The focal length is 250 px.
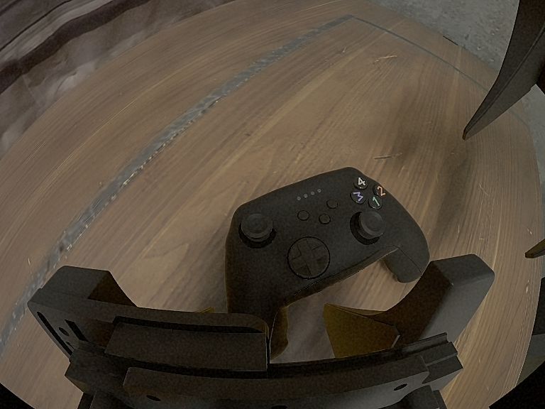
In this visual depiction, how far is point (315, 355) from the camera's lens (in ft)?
0.495

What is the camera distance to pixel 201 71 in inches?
11.43

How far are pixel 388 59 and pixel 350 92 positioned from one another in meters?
0.153

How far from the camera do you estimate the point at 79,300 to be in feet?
0.128

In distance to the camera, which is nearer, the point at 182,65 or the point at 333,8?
the point at 182,65

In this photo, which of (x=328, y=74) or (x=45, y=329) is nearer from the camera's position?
(x=45, y=329)

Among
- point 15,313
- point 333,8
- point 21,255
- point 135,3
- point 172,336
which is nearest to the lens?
point 172,336

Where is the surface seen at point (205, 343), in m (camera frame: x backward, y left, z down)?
(-0.036, 0.011, 0.023)

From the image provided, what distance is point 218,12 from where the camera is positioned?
1.329ft

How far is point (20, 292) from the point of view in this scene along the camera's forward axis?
147 millimetres

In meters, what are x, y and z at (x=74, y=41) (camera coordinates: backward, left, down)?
(-0.237, 0.310, -0.254)

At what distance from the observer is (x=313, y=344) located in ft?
0.507

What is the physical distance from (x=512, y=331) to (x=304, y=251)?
25.7 cm

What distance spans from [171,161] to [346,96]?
215mm

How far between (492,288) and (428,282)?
0.224 meters

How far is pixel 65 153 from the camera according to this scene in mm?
225

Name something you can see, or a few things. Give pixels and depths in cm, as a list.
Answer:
- black controller [348,223]: 14.5 cm

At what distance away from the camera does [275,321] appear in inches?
5.23
